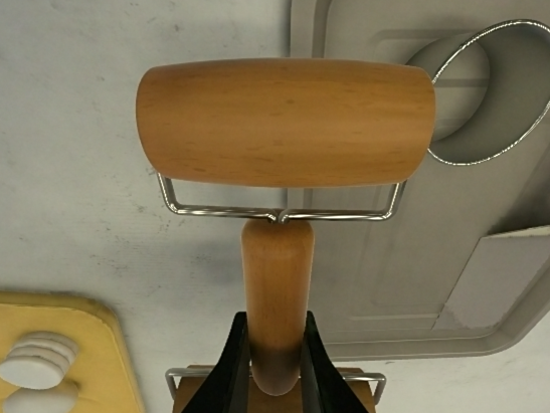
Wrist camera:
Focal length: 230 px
<question>Estimate how far from the lens the metal spatula located at [478, 298] is. Give it in cm. No need to be exact.</question>
<answer>23 centimetres.</answer>
<question>camera to the silver round cutter ring located at [526, 63] distance pls
Give it in cm. No need to be exact.</question>
<answer>10 centimetres.</answer>
<question>how far is the metal spatula located at [478, 298] from the white dumpling wrapper located at [41, 353] in real life
Give it in cm. No need to be exact.</question>
<answer>42 centimetres.</answer>
<question>Does the white dumpling wrapper located at [41, 353] fall at a range of less than 9.8 centimetres from the camera?</question>
<answer>No.</answer>
<question>How far is the point at [229, 277] located from the wooden double-ended rolling pin located at [365, 129] (cm)? No need to be exact.</question>
<answer>19 centimetres.</answer>
